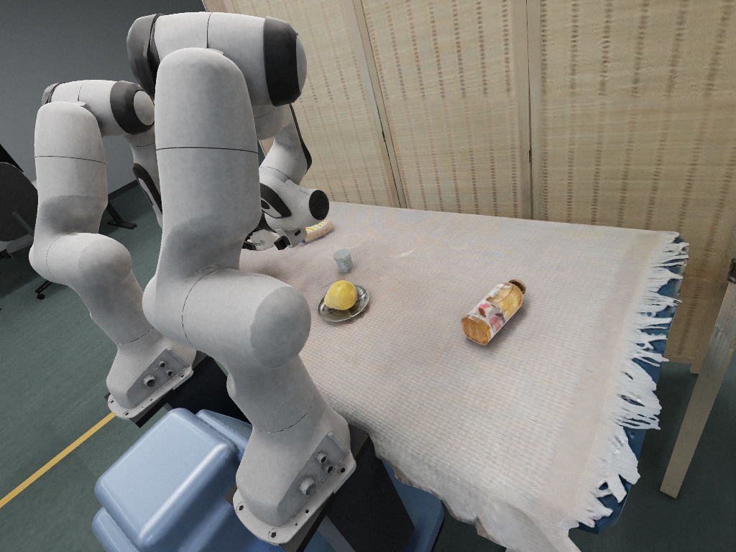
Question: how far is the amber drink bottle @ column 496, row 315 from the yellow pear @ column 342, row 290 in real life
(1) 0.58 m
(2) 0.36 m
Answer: 2

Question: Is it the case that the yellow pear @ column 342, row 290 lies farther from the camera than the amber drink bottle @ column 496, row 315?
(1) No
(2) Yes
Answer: 2

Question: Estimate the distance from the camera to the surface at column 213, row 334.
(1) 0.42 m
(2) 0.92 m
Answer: 1

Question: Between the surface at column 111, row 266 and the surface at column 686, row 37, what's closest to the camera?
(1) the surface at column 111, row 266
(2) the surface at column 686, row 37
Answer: 1

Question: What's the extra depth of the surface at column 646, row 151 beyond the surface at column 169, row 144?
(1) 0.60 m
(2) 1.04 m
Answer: 1

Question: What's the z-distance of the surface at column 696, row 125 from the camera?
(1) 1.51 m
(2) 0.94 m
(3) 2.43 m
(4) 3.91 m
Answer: 2

